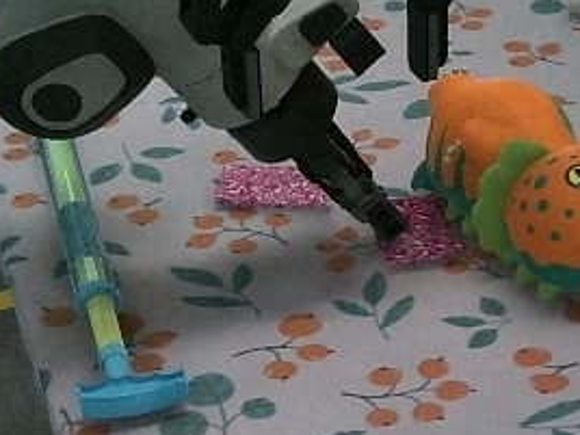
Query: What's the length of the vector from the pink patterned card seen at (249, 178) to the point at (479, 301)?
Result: approximately 0.8 ft
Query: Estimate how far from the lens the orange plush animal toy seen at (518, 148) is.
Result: approximately 3.9 ft
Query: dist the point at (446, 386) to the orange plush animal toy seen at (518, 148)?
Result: approximately 0.6 ft
